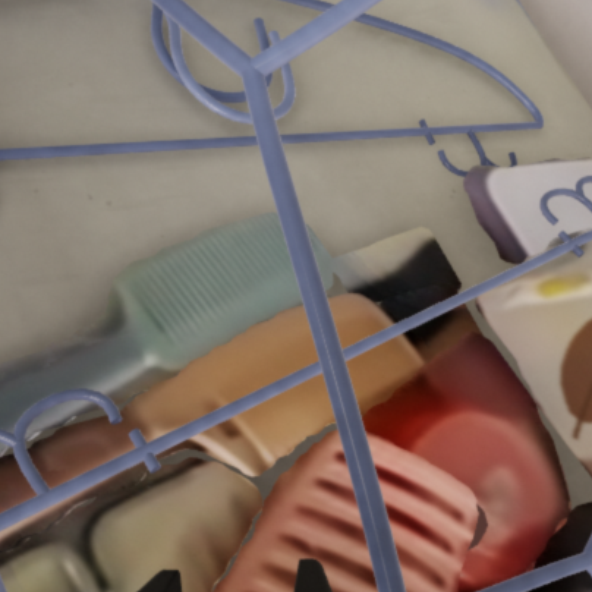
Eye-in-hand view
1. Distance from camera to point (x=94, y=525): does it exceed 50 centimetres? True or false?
False.
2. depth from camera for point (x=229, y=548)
25.8 centimetres.
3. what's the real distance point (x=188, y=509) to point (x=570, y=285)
20.7 centimetres.
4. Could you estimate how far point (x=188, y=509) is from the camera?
26.0 centimetres.
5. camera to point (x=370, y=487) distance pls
15.8 centimetres.
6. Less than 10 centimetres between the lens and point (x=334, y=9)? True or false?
False.
